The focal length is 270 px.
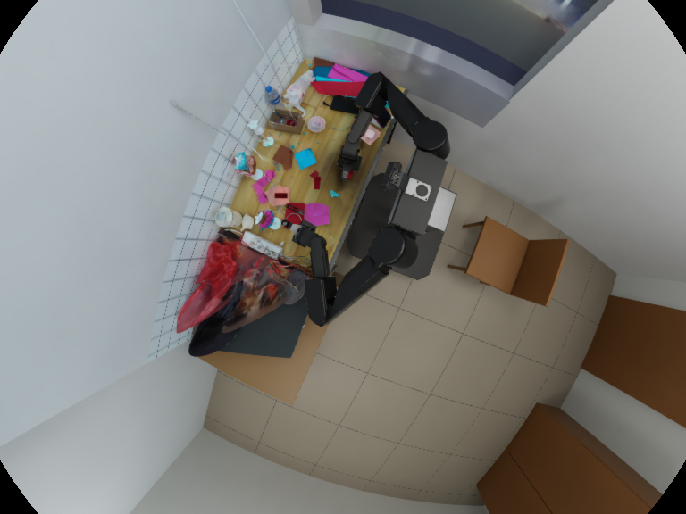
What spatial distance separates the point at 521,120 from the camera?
1.040 meters

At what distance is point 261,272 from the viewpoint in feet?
4.329

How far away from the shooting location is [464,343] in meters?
2.057

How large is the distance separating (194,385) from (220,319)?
0.844 m

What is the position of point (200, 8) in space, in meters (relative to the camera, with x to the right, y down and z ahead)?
(-0.425, -0.742, 0.498)

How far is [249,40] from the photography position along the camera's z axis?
80.4cm

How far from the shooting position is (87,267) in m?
0.564

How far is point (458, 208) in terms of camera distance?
2.022 m

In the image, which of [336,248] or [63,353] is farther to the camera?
[336,248]

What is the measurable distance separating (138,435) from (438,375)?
2.231m

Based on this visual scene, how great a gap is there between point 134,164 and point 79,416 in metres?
0.958

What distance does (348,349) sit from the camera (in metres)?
2.099

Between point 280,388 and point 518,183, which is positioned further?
point 518,183

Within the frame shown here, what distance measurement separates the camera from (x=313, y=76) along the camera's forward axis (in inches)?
50.19

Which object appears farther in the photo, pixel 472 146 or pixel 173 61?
pixel 472 146

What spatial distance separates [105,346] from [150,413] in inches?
29.42

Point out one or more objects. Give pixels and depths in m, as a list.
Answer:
- figurine (247, 162): 1.143 m
- red bag (223, 252): 1.293 m
- black bag (211, 333): 1.374 m

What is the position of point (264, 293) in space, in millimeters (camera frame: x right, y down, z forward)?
(-391, 181, 1331)
